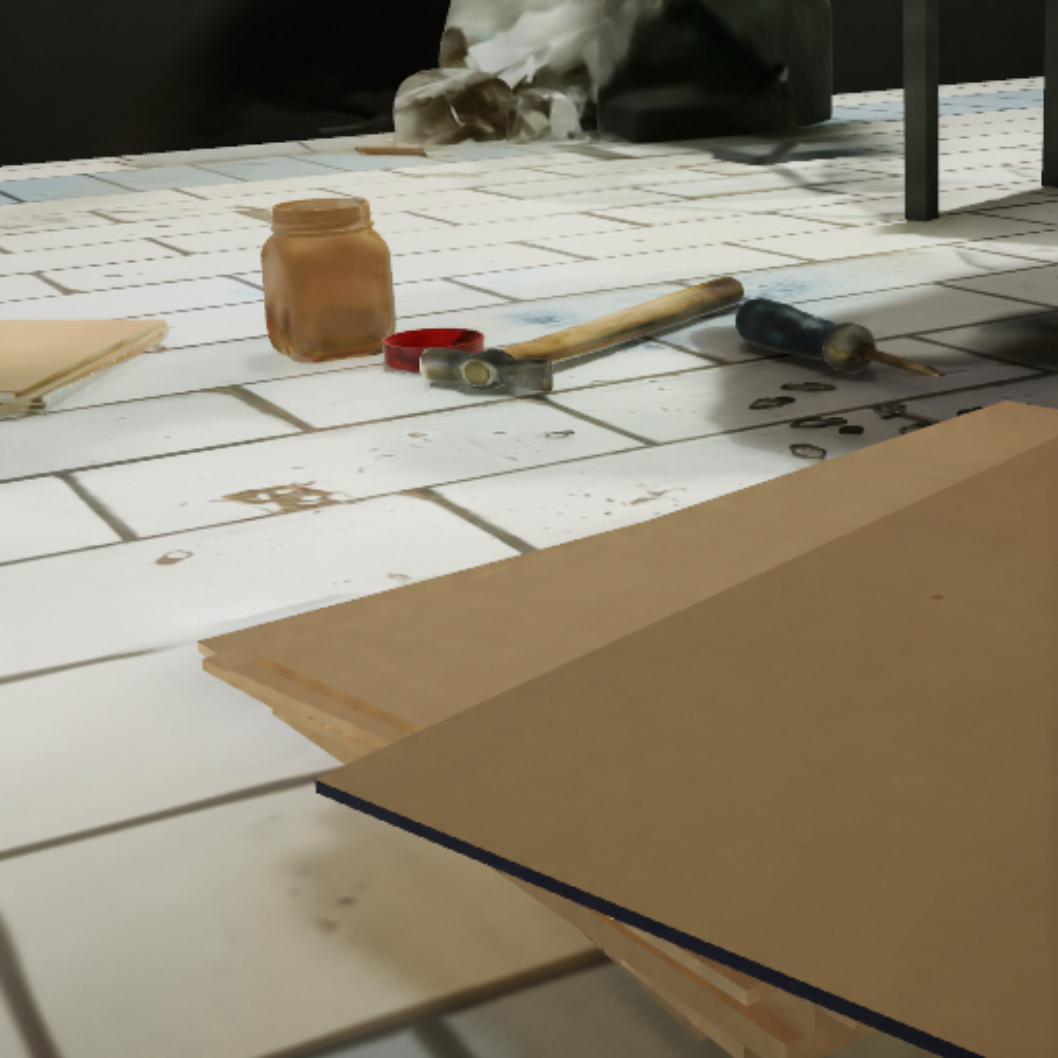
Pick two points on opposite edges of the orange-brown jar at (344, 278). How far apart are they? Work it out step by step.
Real size ≈ 8.3 cm
Edge pixels: (262, 284), (392, 275)
Size in the image = √((392 − 262)² + (284 − 275)²) = 130 px
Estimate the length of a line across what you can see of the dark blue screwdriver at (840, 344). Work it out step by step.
Real size ≈ 2.6 cm
Edge pixels: (834, 367), (847, 322)
Size in the image = √((847 − 834)² + (367 − 322)²) = 47 px
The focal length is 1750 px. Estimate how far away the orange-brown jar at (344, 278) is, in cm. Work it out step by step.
Depth = focal length × real size / size in the image = 1750 × 8.3 / 130 = 111.7 cm
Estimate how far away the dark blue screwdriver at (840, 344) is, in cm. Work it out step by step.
Depth = focal length × real size / size in the image = 1750 × 2.6 / 47 = 96.8 cm
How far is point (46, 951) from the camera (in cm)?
43.7
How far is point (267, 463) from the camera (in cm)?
86.9
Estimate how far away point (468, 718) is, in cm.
37.7
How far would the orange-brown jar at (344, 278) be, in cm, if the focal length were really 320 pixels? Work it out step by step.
Depth = focal length × real size / size in the image = 320 × 8.3 / 130 = 20.4 cm
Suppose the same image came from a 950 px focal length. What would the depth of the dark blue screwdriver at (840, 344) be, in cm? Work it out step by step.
Depth = focal length × real size / size in the image = 950 × 2.6 / 47 = 52.6 cm
